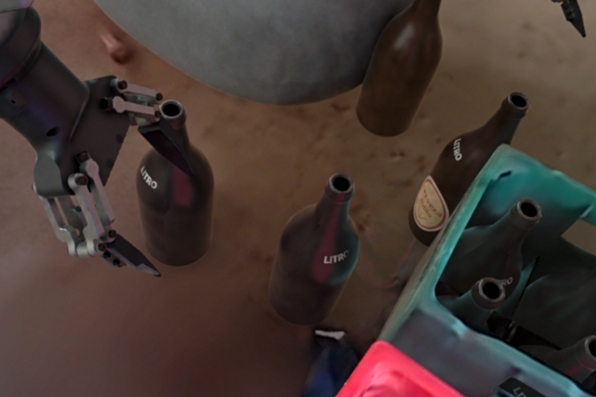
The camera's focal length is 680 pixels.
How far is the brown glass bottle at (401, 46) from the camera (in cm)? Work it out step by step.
True size ≈ 8.8 cm
Endpoints: (379, 37), (439, 63)
Apparent size = √((439 − 379)² + (63 − 37)²) = 65 px
Distance = focal length × true size / apparent size = 680 × 8.8 / 65 = 92.1 cm
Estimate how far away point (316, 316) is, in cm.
84.4
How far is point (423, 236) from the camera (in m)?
0.930
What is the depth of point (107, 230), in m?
0.437
